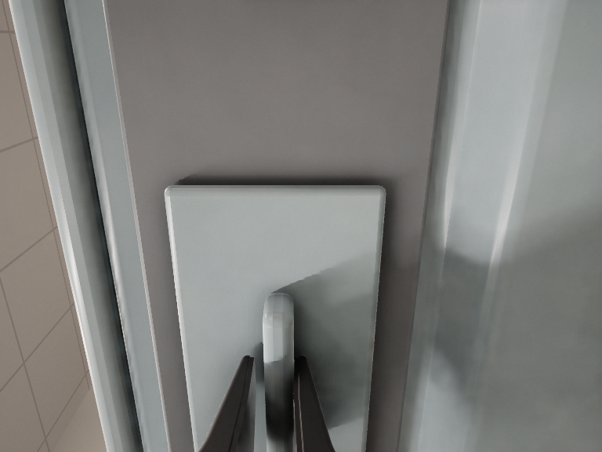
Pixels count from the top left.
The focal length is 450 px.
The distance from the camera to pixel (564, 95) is 8.1 centimeters.
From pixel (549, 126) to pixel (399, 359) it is 6.9 centimeters.
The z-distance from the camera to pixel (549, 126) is 8.3 centimeters.
